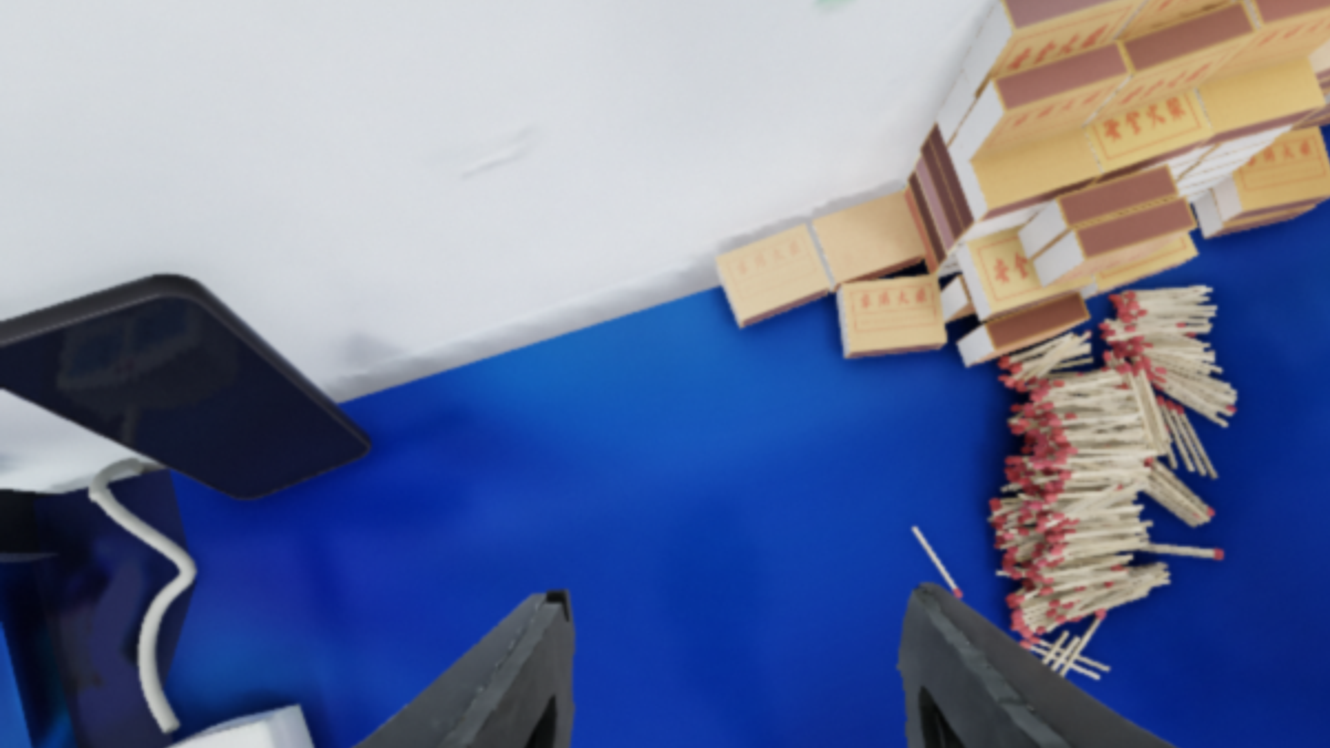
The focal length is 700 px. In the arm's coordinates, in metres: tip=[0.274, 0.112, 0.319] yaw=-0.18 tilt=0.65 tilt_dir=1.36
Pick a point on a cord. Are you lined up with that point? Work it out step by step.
Cord: at (151, 636)
Going straight down, the gripper lands at: (714, 546)
Gap right in the picture ≈ -0.278 m
Gap up in the picture ≈ -0.039 m
Picture right, in the arm's axes = (cos(yaw), sin(yaw)) = (cos(-0.18), sin(-0.18)) = (0.984, -0.179)
Picture up, in the arm's axes = (-sin(yaw), cos(yaw)) = (0.179, 0.984)
Move = gap right × picture right + gap up × picture up = -0.278 × (0.984, -0.179) + (-0.039) × (0.179, 0.984) = (-0.281, 0.011) m
Target = tip + move = (0.274, 0.112) + (-0.281, 0.011) = (-0.007, 0.123) m
Distance to move = √((-0.281)² + 0.011²) = 0.281 m
Lined up (within 0.02 m)? 0.281 ≥ 0.02, so no
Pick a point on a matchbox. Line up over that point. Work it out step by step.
Matchbox: at (992, 337)
Going straight down, the gripper lands at: (714, 546)
Gap right in the picture ≈ 0.134 m
Gap up in the picture ≈ 0.098 m
Picture right, in the arm's axes = (cos(yaw), sin(yaw)) = (cos(-0.18), sin(-0.18)) = (0.984, -0.179)
Picture up, in the arm's axes = (-sin(yaw), cos(yaw)) = (0.179, 0.984)
Move = gap right × picture right + gap up × picture up = 0.134 × (0.984, -0.179) + 0.098 × (0.179, 0.984) = (0.149, 0.072) m
Target = tip + move = (0.274, 0.112) + (0.149, 0.072) = (0.423, 0.184) m
Distance to move = √(0.149² + 0.072²) = 0.165 m
Lined up already (within 0.02 m)? 0.165 ≥ 0.02, so no
